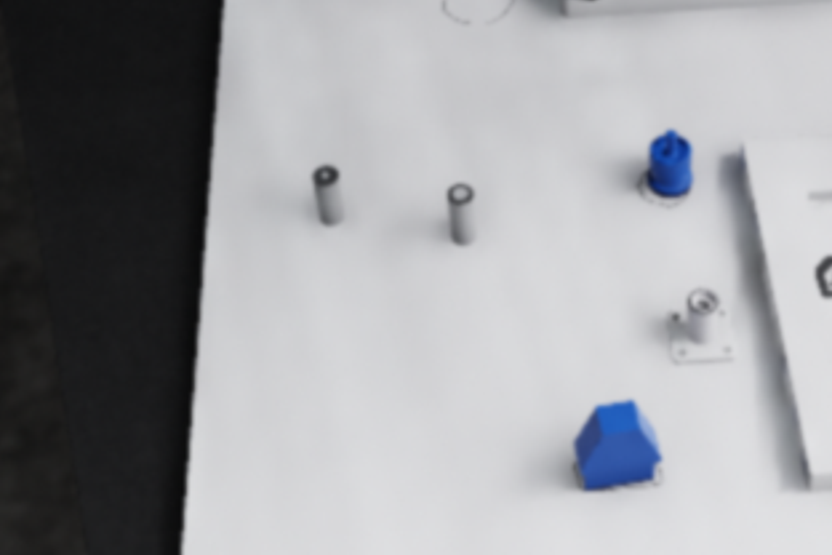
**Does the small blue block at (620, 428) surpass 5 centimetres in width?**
No

